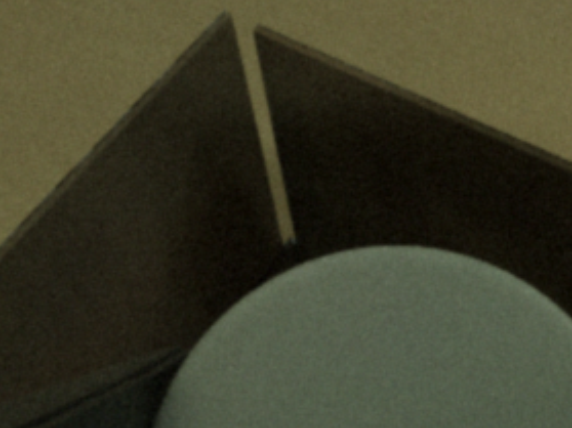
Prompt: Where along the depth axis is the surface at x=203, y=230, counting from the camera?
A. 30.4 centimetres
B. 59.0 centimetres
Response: A

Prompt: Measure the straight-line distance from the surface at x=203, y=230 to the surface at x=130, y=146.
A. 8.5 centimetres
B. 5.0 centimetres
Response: B

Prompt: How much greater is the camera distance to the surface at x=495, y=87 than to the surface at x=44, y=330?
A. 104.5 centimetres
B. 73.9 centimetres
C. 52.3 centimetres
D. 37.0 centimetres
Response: D

